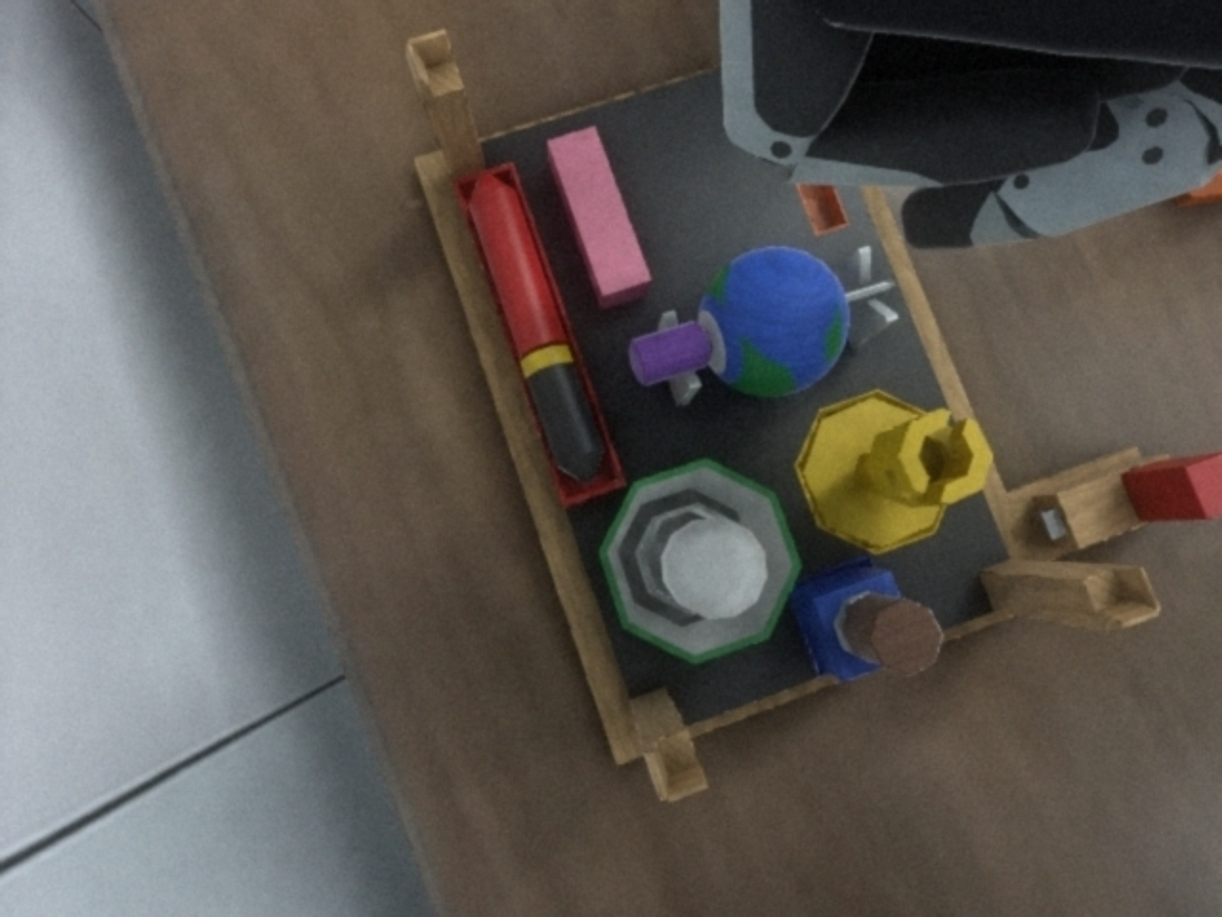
Straight-line distance, the globe at (760, 295) to the purple cylinder at (661, 358): 1.4 in.
The longest visible dimension of the black cylinder at (560, 405) is 1.8 in.
The real width of the globe at (760, 295) is roughly 1.7 in.
To grasp the white knob at (711, 566), the gripper must open about 1.2 in.
Width-wise, the black cylinder at (560, 405) comes in at 0.6 in.
The range from the camera to the globe at (760, 295) is 7.8 in.
The brown cylinder at (892, 635) has a depth from the camera of 7.5 in.
